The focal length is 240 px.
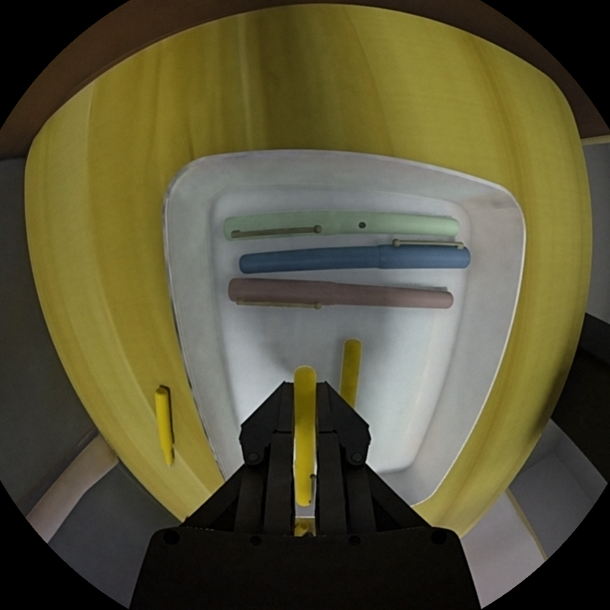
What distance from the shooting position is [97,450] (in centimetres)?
18.9

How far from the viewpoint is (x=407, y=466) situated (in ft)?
0.656

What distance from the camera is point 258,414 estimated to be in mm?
103

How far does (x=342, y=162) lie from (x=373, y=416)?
179 millimetres

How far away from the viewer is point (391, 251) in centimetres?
12.5

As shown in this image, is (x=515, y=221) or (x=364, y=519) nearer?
(x=364, y=519)

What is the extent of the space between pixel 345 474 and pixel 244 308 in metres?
0.111

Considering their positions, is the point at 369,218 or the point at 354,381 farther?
the point at 354,381

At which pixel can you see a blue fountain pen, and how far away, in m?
[372, 256], 0.126 m

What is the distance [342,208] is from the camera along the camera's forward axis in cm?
13.1

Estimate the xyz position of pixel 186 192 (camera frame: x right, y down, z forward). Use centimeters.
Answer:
(-5.7, -5.4, 9.8)

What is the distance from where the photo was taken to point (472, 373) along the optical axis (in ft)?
0.441

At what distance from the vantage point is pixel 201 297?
13.0 cm

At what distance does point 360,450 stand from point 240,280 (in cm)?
10.5

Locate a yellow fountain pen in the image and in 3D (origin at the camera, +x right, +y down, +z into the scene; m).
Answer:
(352,363), at (0.030, 0.037, 0.147)

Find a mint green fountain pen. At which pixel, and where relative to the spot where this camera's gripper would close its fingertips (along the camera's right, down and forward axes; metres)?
[392,224], offset (0.048, -0.099, -0.009)

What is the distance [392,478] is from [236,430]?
0.166 metres

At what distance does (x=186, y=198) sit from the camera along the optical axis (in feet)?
0.333

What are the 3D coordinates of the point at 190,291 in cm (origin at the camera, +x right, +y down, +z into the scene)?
(-6.0, -0.7, 11.7)

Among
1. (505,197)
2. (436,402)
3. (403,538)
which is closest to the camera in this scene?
(403,538)
